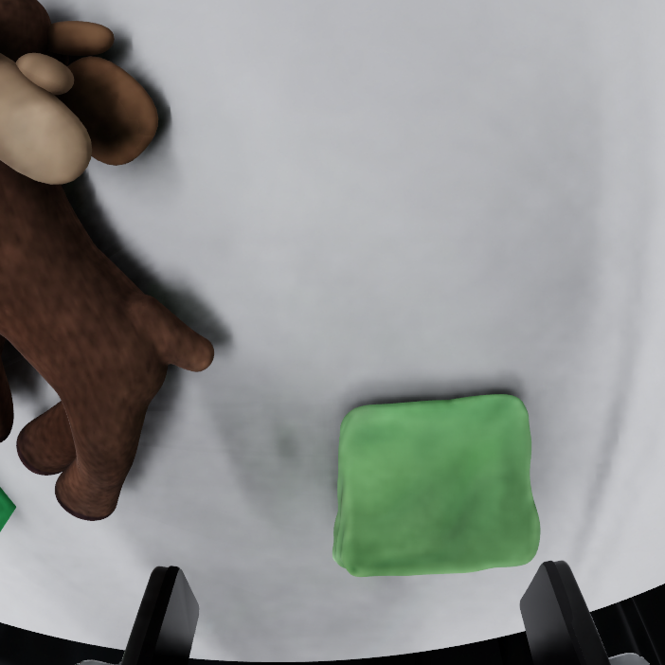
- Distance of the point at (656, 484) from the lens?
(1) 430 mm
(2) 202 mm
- (2) 202 mm
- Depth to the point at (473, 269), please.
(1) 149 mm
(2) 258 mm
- (1) 149 mm
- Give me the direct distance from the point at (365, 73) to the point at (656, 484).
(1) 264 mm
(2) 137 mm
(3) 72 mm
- (1) 264 mm
